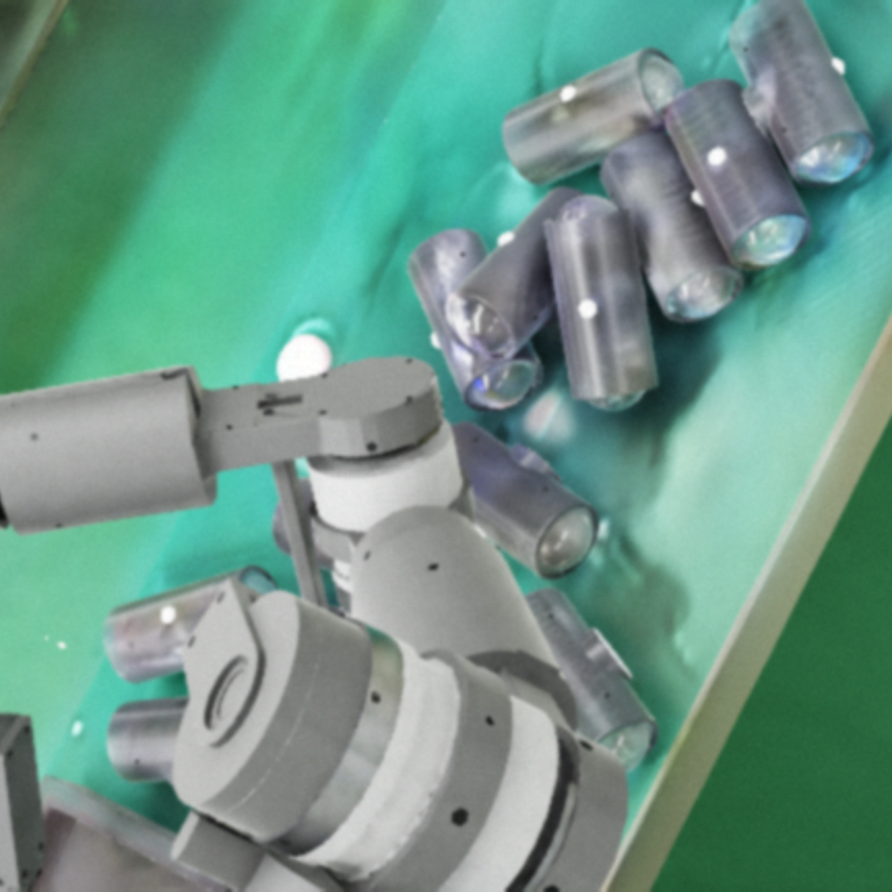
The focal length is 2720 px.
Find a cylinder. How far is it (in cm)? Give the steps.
Location: (645, 87)
Edge pixels: (510, 158), (683, 78)
Apparent size = √((683 - 510)² + (158 - 78)²) = 191 px
Physical size ≈ 11.4 cm
Distance = focal length · physical size / apparent size = 2720 · 11.4 / 191 = 162.3 cm
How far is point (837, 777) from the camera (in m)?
2.206
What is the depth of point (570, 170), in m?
1.589
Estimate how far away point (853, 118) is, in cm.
148.2
